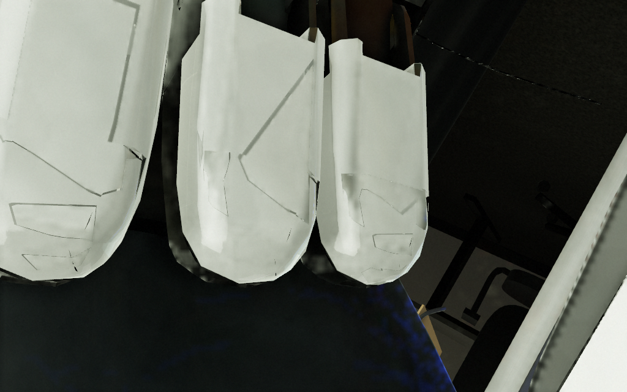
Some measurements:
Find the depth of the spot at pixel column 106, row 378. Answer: 74 mm
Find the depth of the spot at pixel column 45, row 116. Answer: 52 mm
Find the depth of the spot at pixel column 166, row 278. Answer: 93 mm
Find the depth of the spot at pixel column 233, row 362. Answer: 87 mm
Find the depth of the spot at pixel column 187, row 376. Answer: 81 mm
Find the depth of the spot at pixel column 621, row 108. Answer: 1810 mm
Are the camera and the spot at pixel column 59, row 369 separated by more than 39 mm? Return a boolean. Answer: true
